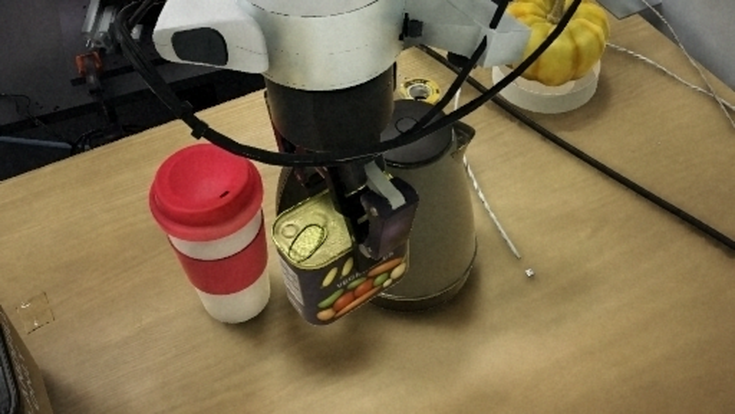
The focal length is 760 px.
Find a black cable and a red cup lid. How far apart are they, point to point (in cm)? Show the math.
Black cable: at (570, 147), depth: about 87.5 cm
Red cup lid: at (208, 183), depth: about 63.3 cm
Gap across the image: about 36.8 cm
Depth gap = 87.5 - 63.3 = 24.2 cm
Total distance = sqrt(gap across the image^2 + depth gap^2) = sqrt(36.8^2 + 24.2^2) = 44.0 cm
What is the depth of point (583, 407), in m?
0.68
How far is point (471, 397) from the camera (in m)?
0.69
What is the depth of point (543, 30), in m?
0.87
